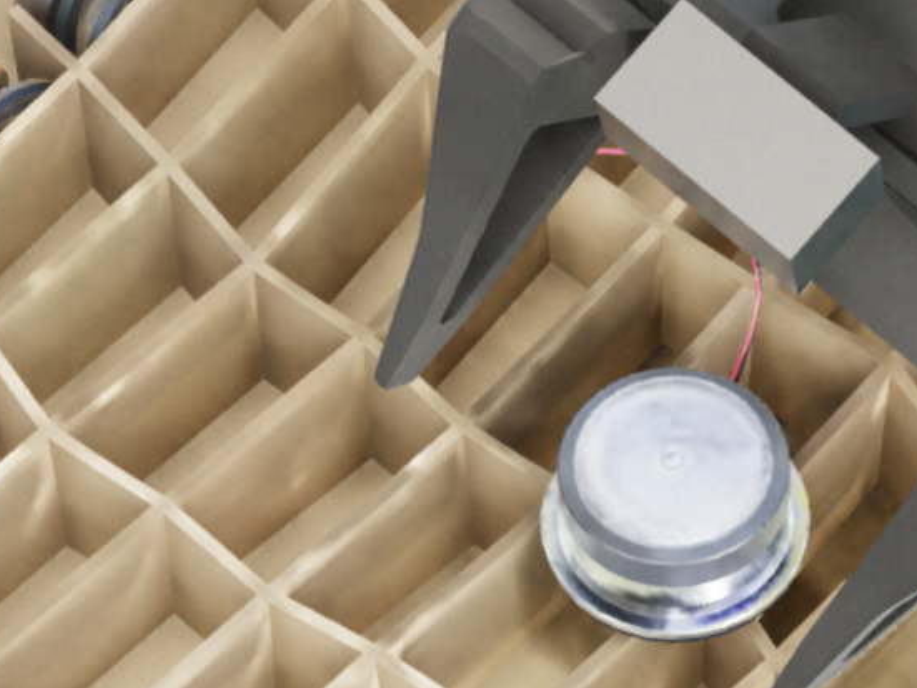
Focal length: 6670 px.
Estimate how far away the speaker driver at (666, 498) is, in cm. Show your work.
Actual span ~ 5.4 cm
Opposite edges: (626, 376), (713, 637)
Span in pixels = sqrt((713 - 626)**2 + (637 - 376)**2) = 275 px
Depth = focal length * actual span / span in pixels = 6670 * 5.4 / 275 = 131.0 cm
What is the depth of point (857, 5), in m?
1.142
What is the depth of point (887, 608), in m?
1.160
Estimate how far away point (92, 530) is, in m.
1.351
